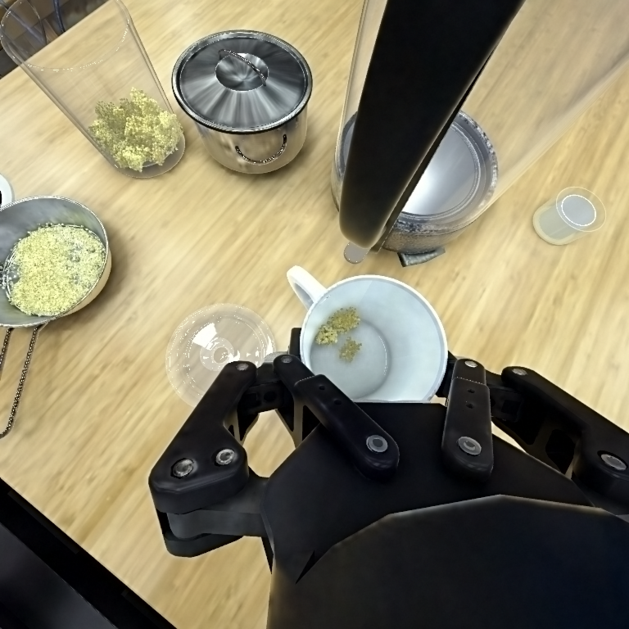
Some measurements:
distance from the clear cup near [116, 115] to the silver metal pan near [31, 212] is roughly 12.5 centimetres
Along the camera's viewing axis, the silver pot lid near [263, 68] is 23.3 centimetres out.
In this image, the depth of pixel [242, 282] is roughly 25.3 centimetres.
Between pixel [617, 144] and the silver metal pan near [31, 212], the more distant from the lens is pixel [617, 144].
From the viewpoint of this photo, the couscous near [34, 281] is 23.8 centimetres away.
